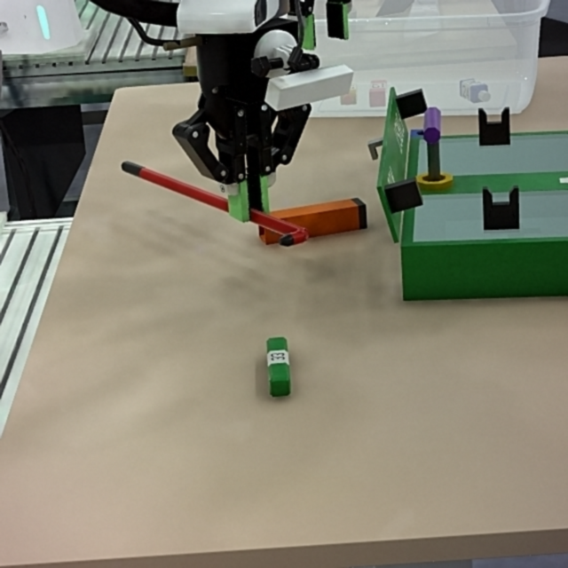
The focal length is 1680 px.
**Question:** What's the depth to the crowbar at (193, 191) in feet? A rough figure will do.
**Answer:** 5ft

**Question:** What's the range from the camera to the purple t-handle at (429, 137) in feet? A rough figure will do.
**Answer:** 5ft

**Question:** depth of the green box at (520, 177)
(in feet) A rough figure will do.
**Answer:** 5ft

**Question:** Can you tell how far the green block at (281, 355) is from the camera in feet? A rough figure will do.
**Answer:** 4ft

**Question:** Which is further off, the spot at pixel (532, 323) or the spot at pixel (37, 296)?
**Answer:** The spot at pixel (37, 296)

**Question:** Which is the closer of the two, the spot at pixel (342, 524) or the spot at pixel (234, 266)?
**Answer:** The spot at pixel (342, 524)

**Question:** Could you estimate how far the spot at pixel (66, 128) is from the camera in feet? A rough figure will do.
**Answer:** 11ft

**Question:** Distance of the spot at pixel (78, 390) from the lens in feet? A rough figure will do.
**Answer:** 4ft

